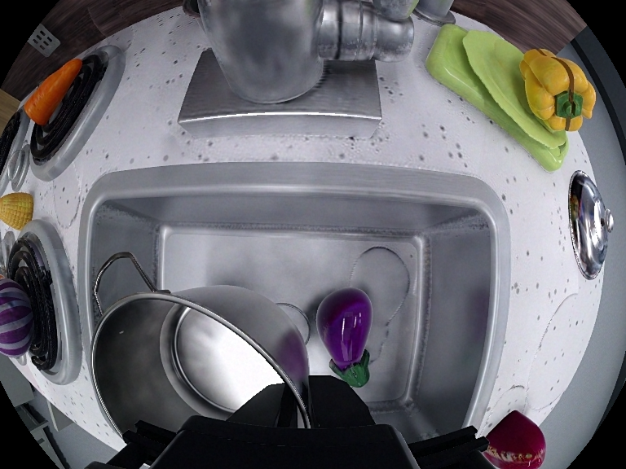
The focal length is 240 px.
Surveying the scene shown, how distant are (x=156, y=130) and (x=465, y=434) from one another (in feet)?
0.608

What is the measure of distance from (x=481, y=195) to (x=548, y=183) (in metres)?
0.076

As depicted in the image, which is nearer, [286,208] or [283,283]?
[286,208]

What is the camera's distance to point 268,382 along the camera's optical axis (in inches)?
4.66

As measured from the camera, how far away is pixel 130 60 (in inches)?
4.44

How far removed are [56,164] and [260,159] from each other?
0.539 feet

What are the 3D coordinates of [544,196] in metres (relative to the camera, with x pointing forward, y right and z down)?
(0.101, 0.150, -0.025)

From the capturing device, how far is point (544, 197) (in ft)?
0.330

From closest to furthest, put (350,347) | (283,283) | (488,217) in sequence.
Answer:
(488,217) → (350,347) → (283,283)

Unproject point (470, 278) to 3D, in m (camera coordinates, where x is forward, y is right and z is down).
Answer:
(0.113, 0.089, 0.025)

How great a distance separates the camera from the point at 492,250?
9.7cm

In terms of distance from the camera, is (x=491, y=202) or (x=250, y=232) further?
(x=250, y=232)

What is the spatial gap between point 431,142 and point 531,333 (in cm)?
12.9

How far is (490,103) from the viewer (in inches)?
3.77

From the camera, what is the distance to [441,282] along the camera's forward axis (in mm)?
144

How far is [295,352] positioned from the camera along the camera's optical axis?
85 millimetres

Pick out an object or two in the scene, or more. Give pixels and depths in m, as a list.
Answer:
- silver pot lid (576, 212): 0.094 m
- purple eggplant (338, 323): 0.139 m

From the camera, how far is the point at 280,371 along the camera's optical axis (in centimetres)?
5.9
